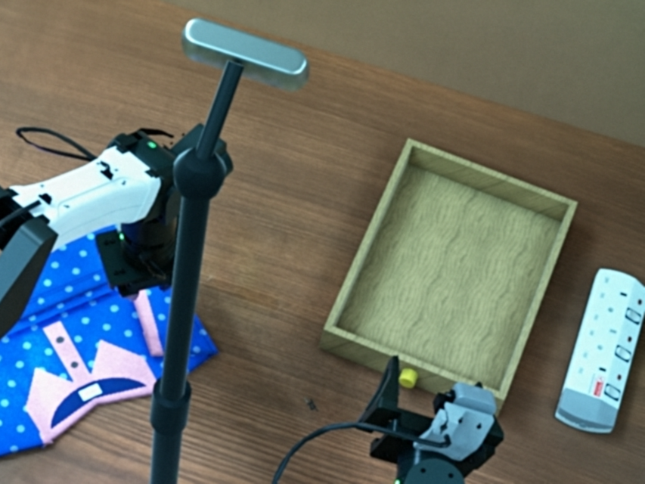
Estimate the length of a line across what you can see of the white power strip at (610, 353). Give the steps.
Actual size ≈ 6.7 cm
Edges: (576, 344), (631, 359)
Apparent size = √((631 - 576)² + (359 - 344)²) = 57 px
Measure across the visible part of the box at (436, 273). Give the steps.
Actual size ≈ 21.6 cm
Edges: (360, 245), (536, 311)
Apparent size = √((536 - 360)² + (311 - 245)²) = 188 px
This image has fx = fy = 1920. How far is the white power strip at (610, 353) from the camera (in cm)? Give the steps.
Depth = focal length × actual size / apparent size = 1920 × 6.7 / 57 = 225.7 cm
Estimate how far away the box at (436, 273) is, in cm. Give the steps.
Depth = focal length × actual size / apparent size = 1920 × 21.6 / 188 = 220.6 cm
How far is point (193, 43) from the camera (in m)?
1.276
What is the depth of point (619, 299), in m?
2.243
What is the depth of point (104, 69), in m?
2.383
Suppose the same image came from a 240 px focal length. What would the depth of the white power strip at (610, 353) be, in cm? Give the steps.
Depth = focal length × actual size / apparent size = 240 × 6.7 / 57 = 28.2 cm
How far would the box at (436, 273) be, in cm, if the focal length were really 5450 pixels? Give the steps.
Depth = focal length × actual size / apparent size = 5450 × 21.6 / 188 = 626.2 cm
